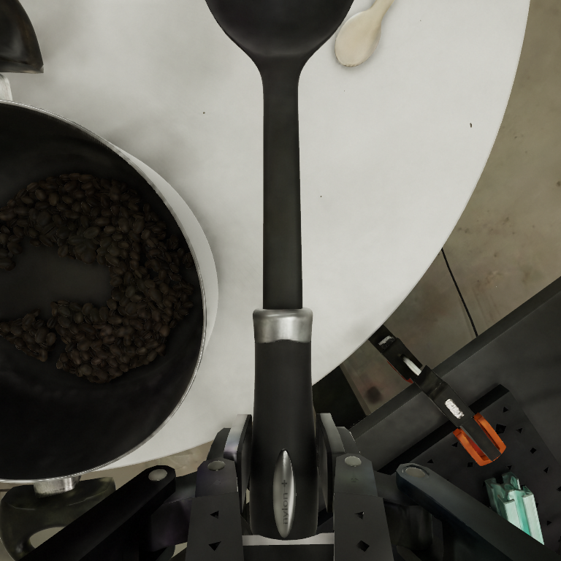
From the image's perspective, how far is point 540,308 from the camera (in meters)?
0.283

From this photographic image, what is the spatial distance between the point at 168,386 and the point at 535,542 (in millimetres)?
279

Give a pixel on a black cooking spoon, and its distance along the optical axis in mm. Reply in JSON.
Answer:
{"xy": [292, 458], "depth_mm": 133}

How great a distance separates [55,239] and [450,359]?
360 millimetres

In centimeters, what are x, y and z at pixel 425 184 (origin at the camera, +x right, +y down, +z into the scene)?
(13.5, -8.9, 31.8)

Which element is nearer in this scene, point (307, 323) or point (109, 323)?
point (307, 323)

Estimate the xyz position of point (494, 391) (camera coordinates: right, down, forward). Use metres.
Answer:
(0.183, 0.094, 0.292)

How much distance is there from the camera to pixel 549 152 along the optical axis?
104.6cm

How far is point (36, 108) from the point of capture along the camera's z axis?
0.623 feet

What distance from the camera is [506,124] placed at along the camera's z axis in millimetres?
1021

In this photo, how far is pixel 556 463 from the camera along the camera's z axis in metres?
0.300

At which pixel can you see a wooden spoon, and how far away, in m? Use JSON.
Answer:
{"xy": [349, 40], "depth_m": 0.288}

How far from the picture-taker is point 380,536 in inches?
3.00

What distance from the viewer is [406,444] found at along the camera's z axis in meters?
0.300

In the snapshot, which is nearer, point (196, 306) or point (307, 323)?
point (307, 323)

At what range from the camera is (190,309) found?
0.322m

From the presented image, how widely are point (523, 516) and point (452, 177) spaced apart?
29.7cm

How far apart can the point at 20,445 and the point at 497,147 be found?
1265 millimetres
